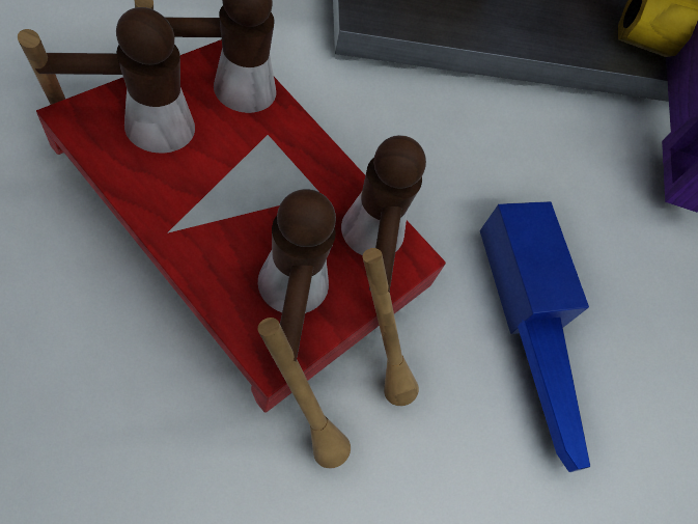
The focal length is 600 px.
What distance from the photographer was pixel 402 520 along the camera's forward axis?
109mm

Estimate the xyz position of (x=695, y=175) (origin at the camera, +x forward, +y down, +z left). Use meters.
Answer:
(0.139, -0.021, -0.086)

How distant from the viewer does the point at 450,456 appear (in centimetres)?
11.6

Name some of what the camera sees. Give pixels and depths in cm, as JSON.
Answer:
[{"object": "blue block", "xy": [521, 250], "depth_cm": 12.6}, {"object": "crew", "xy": [220, 150], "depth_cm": 11.2}]

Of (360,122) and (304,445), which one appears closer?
(304,445)

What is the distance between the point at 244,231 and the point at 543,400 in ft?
0.221

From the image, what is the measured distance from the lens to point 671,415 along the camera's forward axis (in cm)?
12.8

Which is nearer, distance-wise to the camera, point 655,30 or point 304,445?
point 304,445

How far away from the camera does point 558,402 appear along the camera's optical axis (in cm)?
11.6

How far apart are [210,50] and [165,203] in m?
0.036

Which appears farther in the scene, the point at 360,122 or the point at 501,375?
the point at 360,122

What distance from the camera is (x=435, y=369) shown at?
0.124m

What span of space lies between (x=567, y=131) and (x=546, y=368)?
0.253ft

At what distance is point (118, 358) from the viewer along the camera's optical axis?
0.115 meters

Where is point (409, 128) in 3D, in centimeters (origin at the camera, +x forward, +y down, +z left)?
(15.3, -3.4, -1.6)

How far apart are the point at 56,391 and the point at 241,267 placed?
0.041 metres

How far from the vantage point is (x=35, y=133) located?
0.134 m

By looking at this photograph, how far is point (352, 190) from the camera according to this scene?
0.112 m
